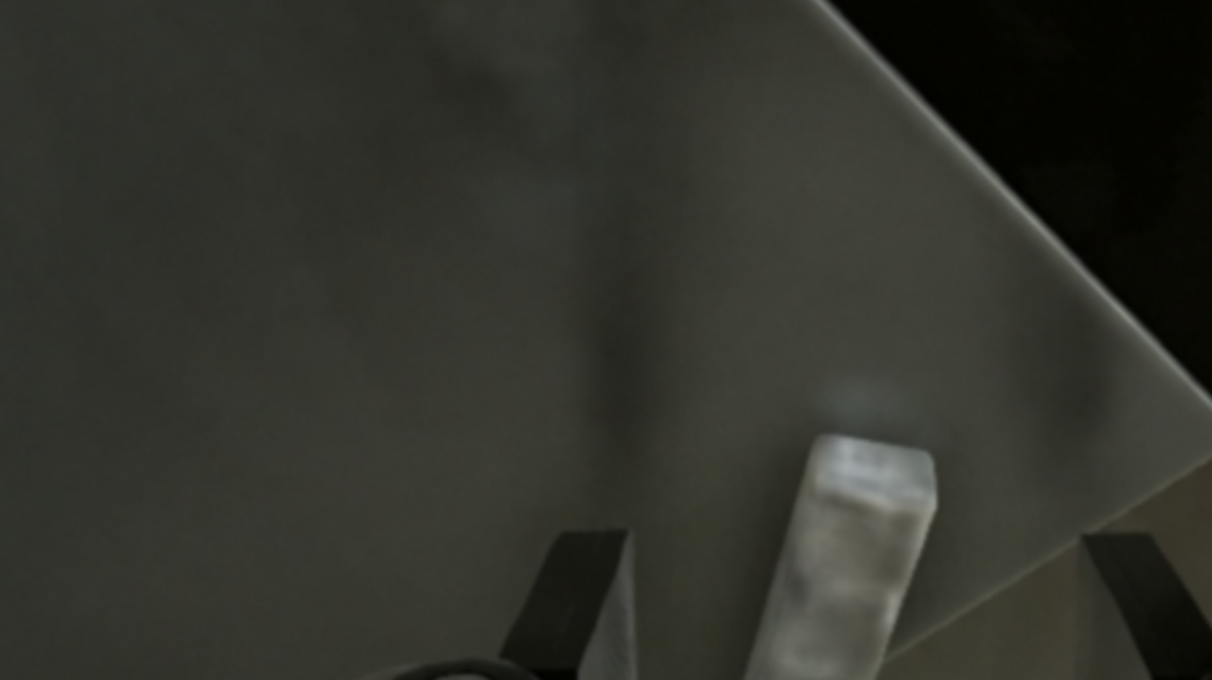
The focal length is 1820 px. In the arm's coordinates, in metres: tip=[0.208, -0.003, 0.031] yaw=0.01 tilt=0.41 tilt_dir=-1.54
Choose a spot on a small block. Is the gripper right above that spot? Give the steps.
Small block: pixel (851, 616)
Going straight down, the gripper lands at: (856, 592)
Error right in the picture ≈ -0.001 m
Error up in the picture ≈ -0.004 m
Picture right, in the arm's axes = (cos(yaw), sin(yaw)) = (cos(0.01), sin(0.01)) = (1.000, 0.010)
Picture up, in the arm's axes = (-sin(yaw), cos(yaw)) = (-0.010, 1.000)
Move = error right × picture right + error up × picture up = -0.001 × (1.000, 0.010) + (-0.004) × (-0.010, 1.000) = (-0.001, -0.004) m
New position = tip + move = (0.208, -0.003) + (-0.001, -0.004) = (0.207, -0.007) m
Distance to move = √((-0.001)² + (-0.004)²) = 0.004 m
Lined up (within 0.02 m)? 0.004 < 0.02, so yes
